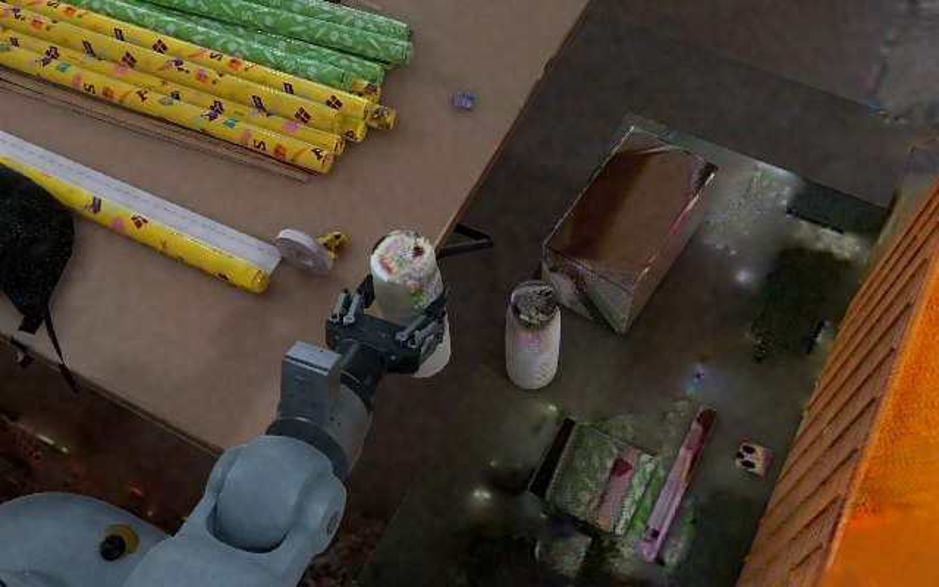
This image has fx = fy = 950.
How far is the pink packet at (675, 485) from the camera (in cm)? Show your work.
Actual size ≈ 22.3 cm
Opposite edges: (643, 558), (710, 408)
Size in pixels = sqrt((710 - 643)^2 + (558 - 408)^2) = 164 px
Depth = focal length * actual size / size in pixels = 950 * 22.3 / 164 = 129.2 cm
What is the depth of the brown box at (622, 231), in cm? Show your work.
Actual size ≈ 27.1 cm
Opposite edges: (570, 308), (679, 148)
Size in pixels = sqrt((679 - 570)^2 + (308 - 148)^2) = 194 px
Depth = focal length * actual size / size in pixels = 950 * 27.1 / 194 = 132.7 cm
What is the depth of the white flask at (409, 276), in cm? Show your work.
Actual size ≈ 6.3 cm
Opposite edges: (374, 284), (439, 270)
Size in pixels = sqrt((439 - 374)^2 + (284 - 270)^2) = 66 px
Depth = focal length * actual size / size in pixels = 950 * 6.3 / 66 = 90.7 cm
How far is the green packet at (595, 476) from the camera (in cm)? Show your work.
Actual size ≈ 13.3 cm
Opposite edges: (546, 452), (639, 499)
Size in pixels = sqrt((639 - 546)^2 + (499 - 452)^2) = 104 px
Depth = focal length * actual size / size in pixels = 950 * 13.3 / 104 = 121.5 cm
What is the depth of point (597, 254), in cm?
125.7
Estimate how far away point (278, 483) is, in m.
0.682
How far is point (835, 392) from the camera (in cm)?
108.0
